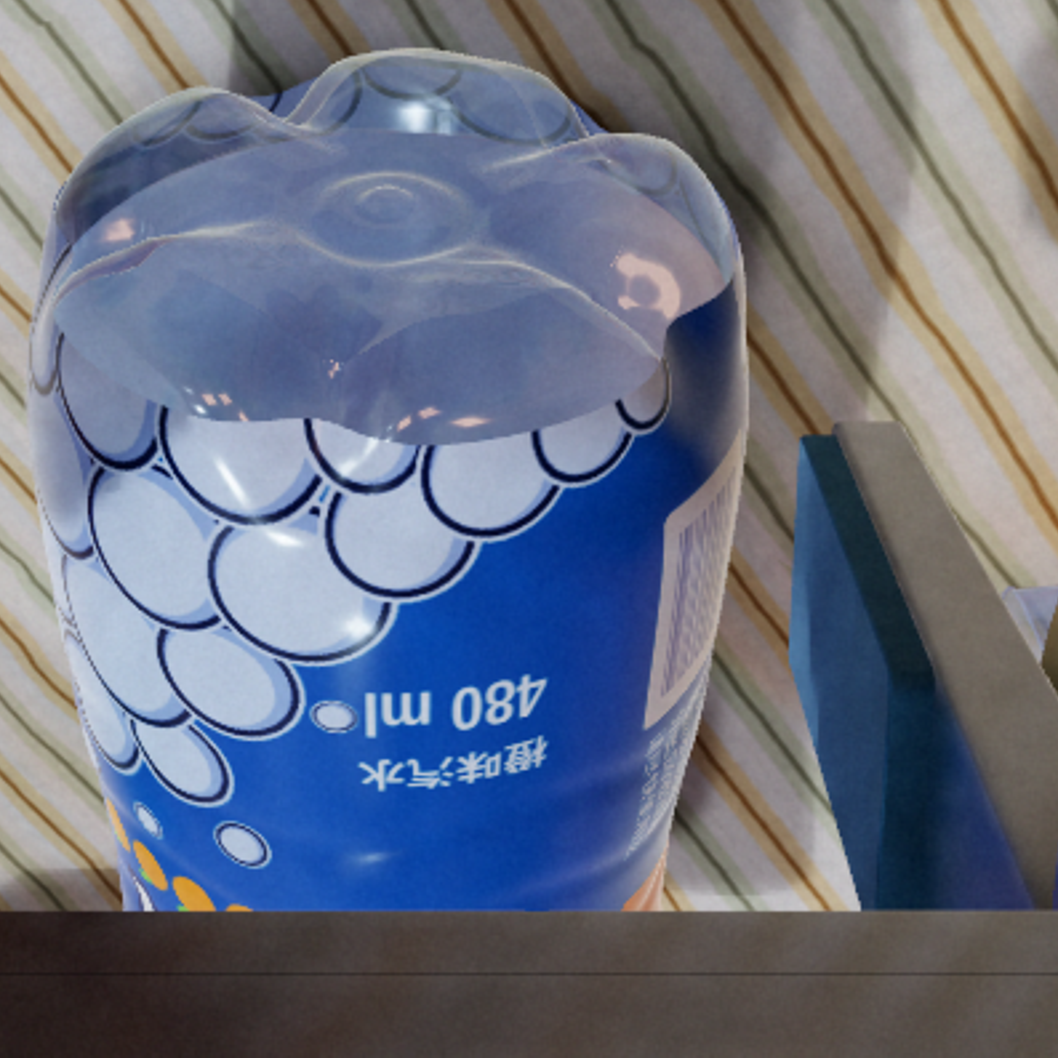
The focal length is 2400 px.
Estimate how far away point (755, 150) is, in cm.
24.3
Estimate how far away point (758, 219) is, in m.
0.248
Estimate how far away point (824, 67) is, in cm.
23.6
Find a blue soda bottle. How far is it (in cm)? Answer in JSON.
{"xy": [478, 443], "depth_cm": 19.3}
